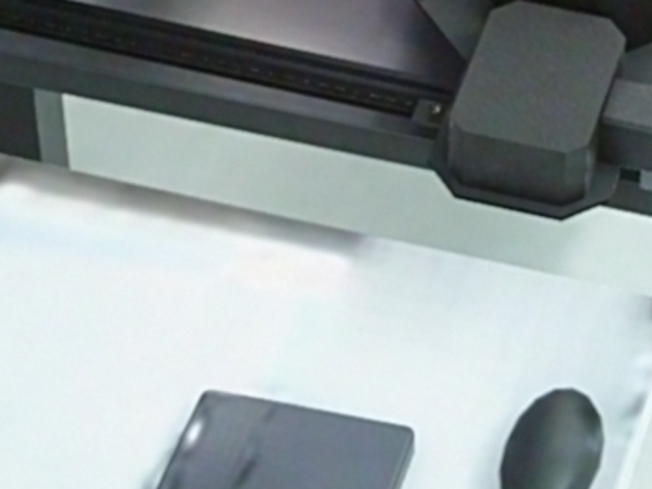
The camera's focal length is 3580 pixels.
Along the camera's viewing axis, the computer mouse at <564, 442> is 1.96 metres out.
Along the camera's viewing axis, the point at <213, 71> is 2.18 metres out.
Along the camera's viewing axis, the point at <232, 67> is 2.18 metres out.
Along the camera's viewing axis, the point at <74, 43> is 2.20 metres out.
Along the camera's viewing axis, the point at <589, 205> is 2.07 metres out.
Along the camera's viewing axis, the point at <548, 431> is 1.96 metres out.
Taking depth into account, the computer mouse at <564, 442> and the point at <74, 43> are 0.44 metres apart.
